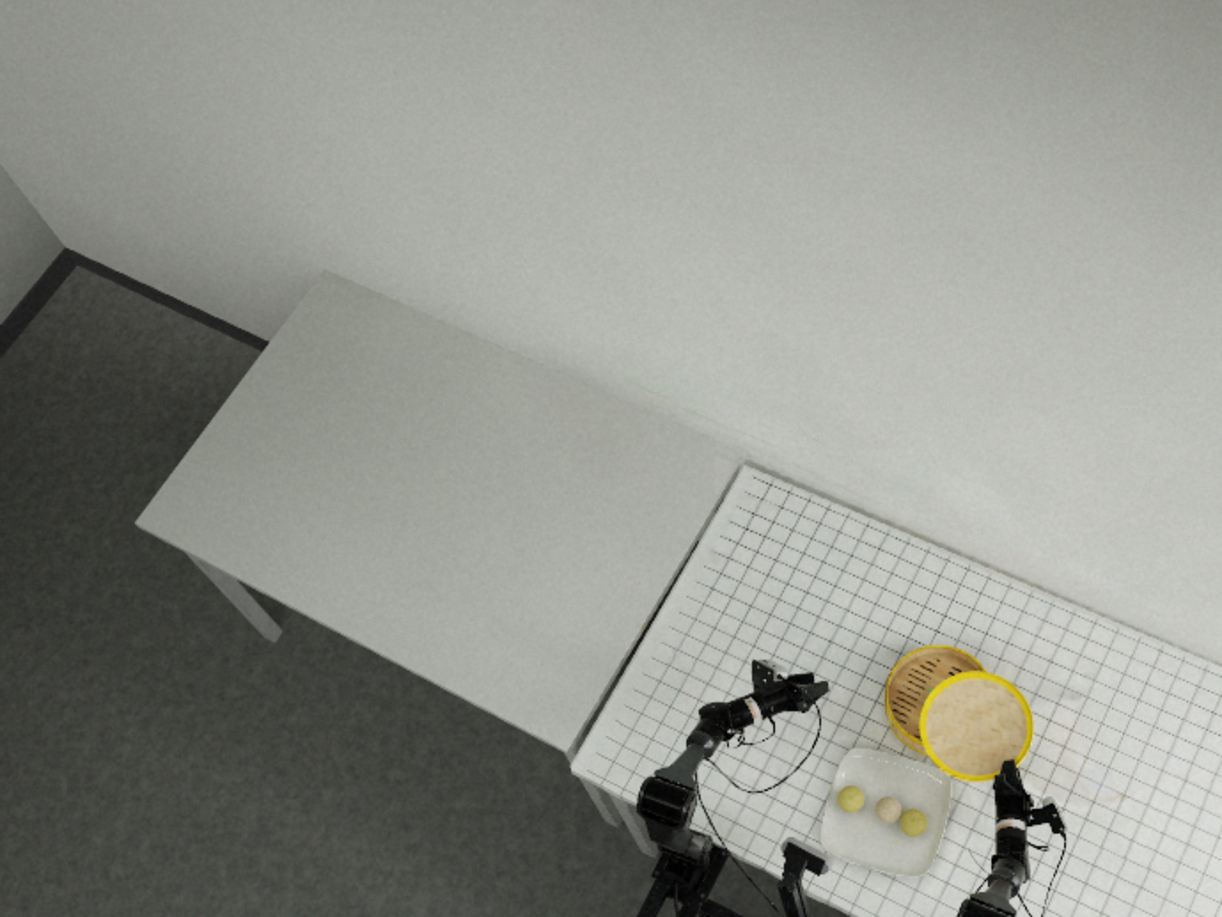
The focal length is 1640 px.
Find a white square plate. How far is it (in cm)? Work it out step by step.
Location: (919, 783)
Edges: (828, 796), (945, 829)
Size in pixels = sqrt((945 - 828)^2 + (829 - 796)^2) = 122 px
Real size: about 24.0 cm
Depth = focal length * real size / size in pixels = 1640 * 24.0 / 122 = 322.6 cm
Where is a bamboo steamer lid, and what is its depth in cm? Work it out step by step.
Location: (976, 721)
Edges: (918, 726), (1034, 726)
Size in pixels = 1034 - 918 = 116 px
Real size: about 22.1 cm
Depth = focal length * real size / size in pixels = 1640 * 22.1 / 116 = 312.4 cm
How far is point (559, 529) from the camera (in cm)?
366.6
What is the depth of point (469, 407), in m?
3.84
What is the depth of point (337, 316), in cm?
401.1
